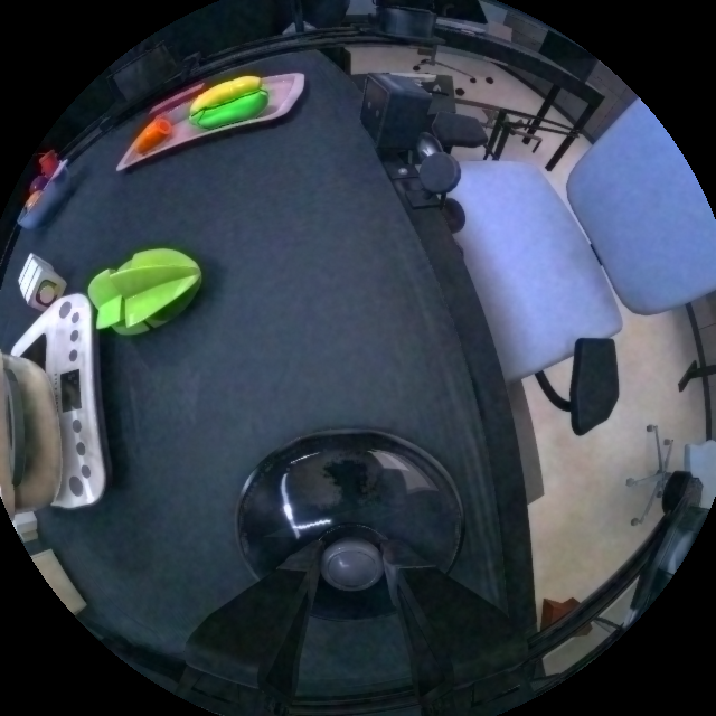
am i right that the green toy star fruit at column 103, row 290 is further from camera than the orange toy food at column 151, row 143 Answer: No.
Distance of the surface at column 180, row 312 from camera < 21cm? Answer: Yes.
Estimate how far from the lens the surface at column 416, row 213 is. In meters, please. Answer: About 0.151m.
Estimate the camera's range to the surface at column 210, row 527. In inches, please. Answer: About 4.5in.
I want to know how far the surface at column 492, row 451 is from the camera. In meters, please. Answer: About 0.125m.
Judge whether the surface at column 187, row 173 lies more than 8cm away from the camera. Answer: Yes.
